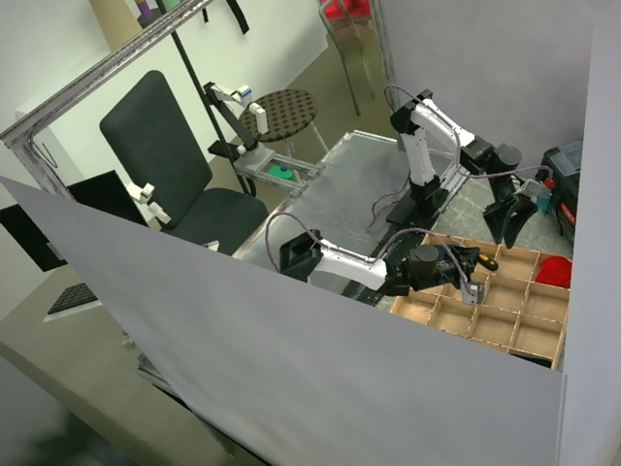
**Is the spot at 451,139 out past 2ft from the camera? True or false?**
True

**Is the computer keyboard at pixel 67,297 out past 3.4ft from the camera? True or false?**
True

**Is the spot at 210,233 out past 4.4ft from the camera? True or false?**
True

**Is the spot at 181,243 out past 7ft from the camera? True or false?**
False

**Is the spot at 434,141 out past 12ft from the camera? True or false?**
False

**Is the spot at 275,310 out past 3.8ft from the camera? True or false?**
False

